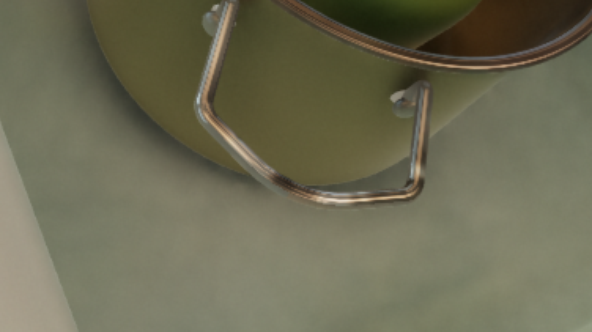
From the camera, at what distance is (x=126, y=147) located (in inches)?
7.25

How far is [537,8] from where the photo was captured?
186 mm

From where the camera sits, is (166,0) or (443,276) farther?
(443,276)

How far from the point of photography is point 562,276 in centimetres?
21.3

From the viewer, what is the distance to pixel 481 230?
0.21 m

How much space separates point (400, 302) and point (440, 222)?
23mm

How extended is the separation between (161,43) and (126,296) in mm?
49

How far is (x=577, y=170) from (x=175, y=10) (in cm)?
12.1

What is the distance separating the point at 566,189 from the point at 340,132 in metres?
0.08

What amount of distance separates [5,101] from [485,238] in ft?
0.36

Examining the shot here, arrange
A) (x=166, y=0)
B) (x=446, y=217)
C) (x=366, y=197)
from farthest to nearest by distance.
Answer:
(x=446, y=217)
(x=166, y=0)
(x=366, y=197)

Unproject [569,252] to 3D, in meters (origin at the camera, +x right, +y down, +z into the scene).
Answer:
(0.066, 0.021, 0.217)

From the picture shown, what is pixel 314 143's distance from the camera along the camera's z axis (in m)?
0.17

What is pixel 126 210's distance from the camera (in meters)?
0.18

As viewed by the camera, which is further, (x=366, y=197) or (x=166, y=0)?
(x=166, y=0)

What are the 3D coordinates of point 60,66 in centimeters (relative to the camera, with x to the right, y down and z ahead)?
(-4.9, -2.1, 18.6)

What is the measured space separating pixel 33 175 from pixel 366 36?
0.250 feet

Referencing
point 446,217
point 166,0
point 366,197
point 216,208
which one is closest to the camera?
point 366,197

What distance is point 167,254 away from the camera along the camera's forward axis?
17.8 centimetres

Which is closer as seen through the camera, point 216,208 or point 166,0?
point 166,0

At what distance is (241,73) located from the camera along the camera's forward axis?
15.5cm

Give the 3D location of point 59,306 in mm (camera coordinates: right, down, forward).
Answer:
(-29, 17, 108)

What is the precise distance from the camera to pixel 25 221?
0.364ft
